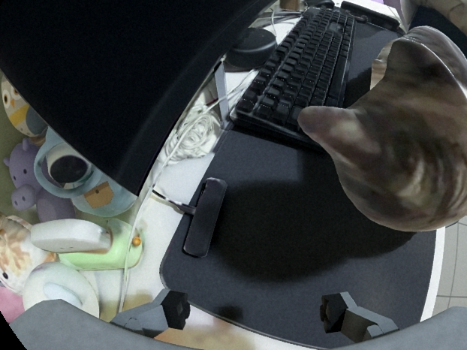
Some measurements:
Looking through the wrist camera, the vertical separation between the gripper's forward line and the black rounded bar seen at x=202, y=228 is 10 millimetres up.
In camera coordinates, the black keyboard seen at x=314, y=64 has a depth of 306 millimetres.
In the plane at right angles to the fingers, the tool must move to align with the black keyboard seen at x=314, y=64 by 86 millimetres to the right and 233 millimetres up.
